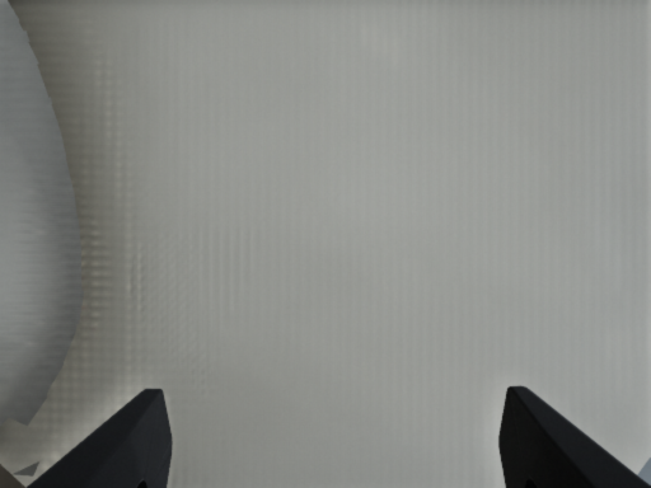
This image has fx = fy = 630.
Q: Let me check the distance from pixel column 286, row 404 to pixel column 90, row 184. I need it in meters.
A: approximately 0.080 m
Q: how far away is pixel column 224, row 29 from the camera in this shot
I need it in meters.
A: approximately 0.176 m
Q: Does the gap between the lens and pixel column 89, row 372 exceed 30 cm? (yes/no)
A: no
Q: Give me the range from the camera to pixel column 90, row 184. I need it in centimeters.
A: approximately 16.5 cm
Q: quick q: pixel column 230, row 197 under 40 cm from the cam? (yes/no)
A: yes
